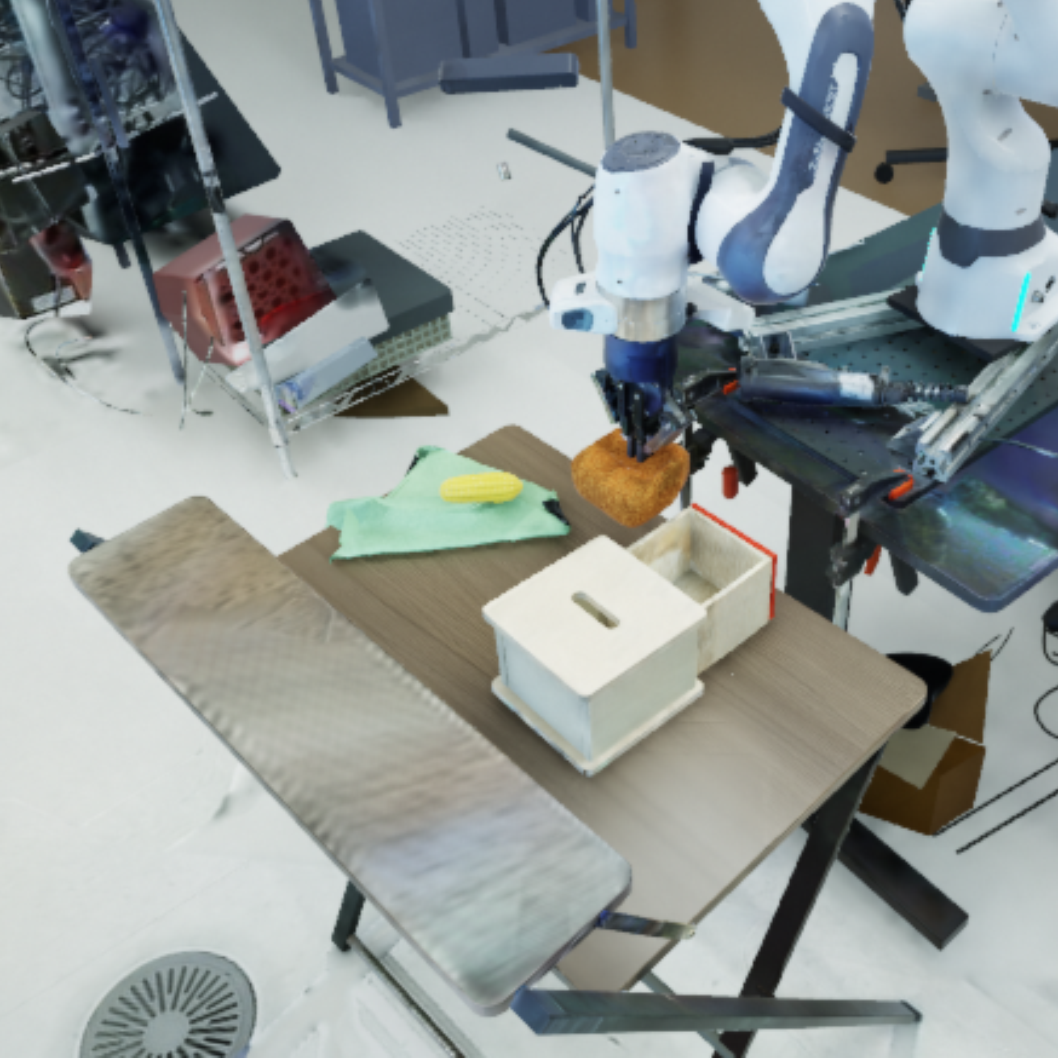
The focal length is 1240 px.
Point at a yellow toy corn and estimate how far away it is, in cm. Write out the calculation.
Position in the image: (480, 487)
Edge pixels: (441, 487), (522, 487)
Size in pixels = 522 − 441 = 81 px
Real size ≈ 9.2 cm
Distance = focal length × real size / size in pixels = 1240 × 9.2 / 81 = 140.8 cm
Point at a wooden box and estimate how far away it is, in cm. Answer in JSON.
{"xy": [579, 650], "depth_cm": 109.2}
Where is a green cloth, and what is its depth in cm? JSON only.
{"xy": [417, 495], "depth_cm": 143.1}
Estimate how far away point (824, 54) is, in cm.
101.2
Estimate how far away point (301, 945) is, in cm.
176.1
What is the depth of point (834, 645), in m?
1.243
